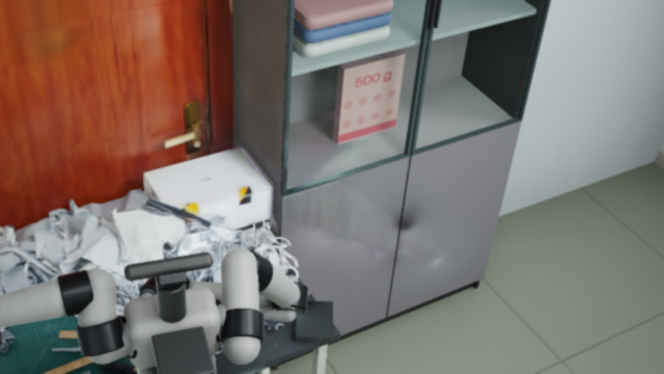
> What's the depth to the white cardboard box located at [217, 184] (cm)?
283cm.
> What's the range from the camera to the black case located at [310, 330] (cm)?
252cm.
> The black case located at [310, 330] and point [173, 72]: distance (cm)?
89cm.
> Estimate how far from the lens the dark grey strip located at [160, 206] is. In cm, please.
271cm.
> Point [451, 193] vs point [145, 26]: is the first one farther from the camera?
Yes.
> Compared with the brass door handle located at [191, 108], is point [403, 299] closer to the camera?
No.
